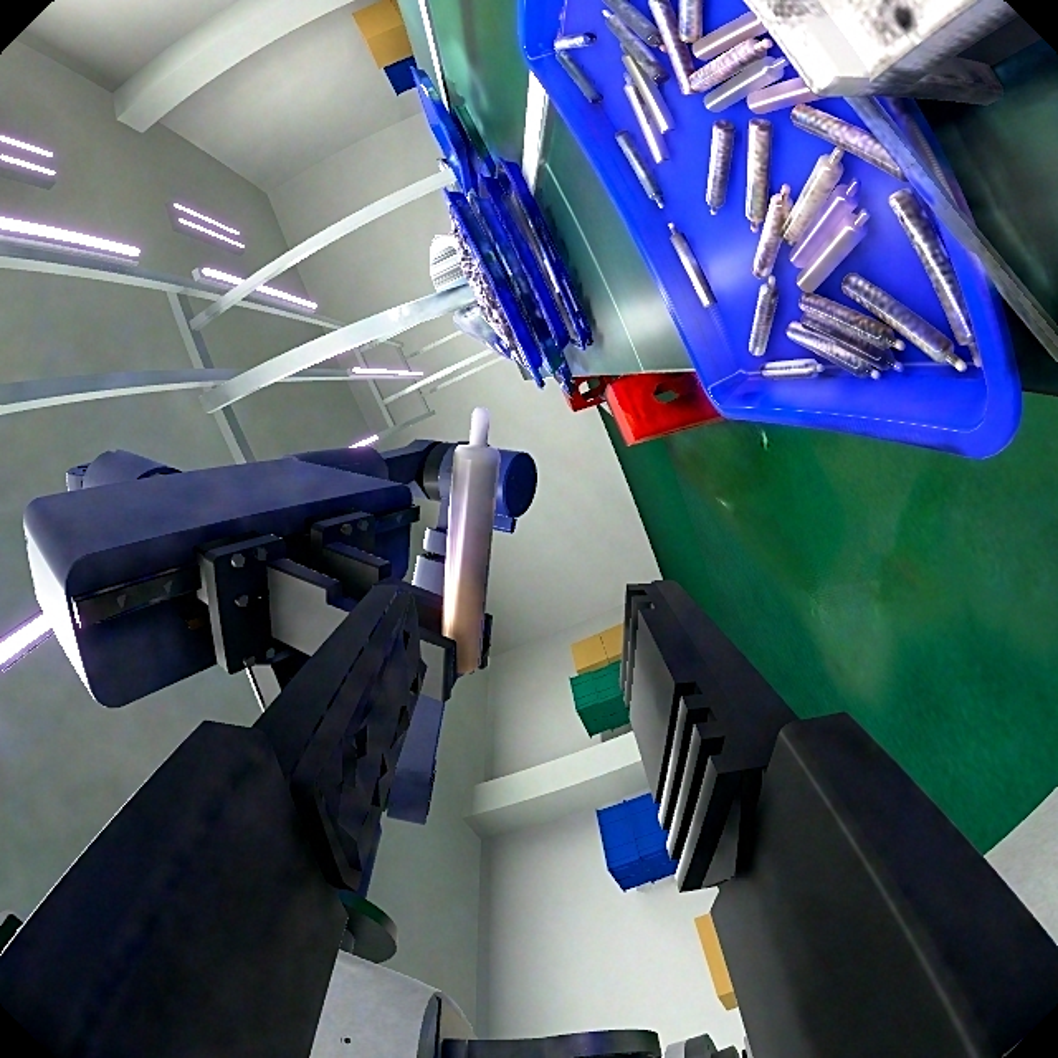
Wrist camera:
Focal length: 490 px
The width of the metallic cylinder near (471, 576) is 1.1 cm.
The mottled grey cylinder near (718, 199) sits 21.1 cm from the camera.
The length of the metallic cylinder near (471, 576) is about 6.4 cm.
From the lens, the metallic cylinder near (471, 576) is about 11.2 cm away.
